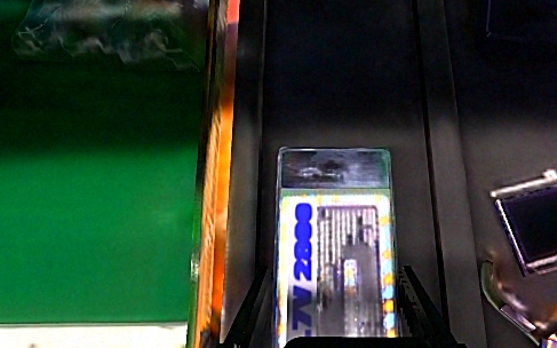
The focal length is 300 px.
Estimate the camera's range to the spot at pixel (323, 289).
13.0 centimetres
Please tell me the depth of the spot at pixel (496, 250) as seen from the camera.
16.6 centimetres
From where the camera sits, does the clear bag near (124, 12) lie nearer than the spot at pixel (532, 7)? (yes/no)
no
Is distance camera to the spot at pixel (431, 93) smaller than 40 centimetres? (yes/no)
yes
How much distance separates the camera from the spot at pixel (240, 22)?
24.4 centimetres
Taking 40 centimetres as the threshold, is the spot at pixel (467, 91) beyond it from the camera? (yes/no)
no
